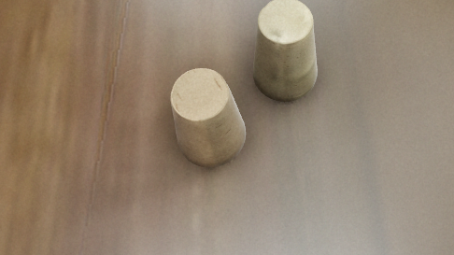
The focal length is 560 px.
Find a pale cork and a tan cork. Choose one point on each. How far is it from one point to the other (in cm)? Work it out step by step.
Pale cork: at (294, 27), depth ≈ 15.6 cm
Tan cork: at (217, 136), depth ≈ 15.5 cm
Gap in the image plane ≈ 3.7 cm
Depth gap = 15.6 - 15.5 = 0.1 cm
Total distance = √(gap in the image plane² + depth gap²) = √(3.7² + 0.1²) = 3.7 cm
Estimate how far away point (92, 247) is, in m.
0.159
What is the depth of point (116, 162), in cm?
17.1
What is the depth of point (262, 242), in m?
0.159
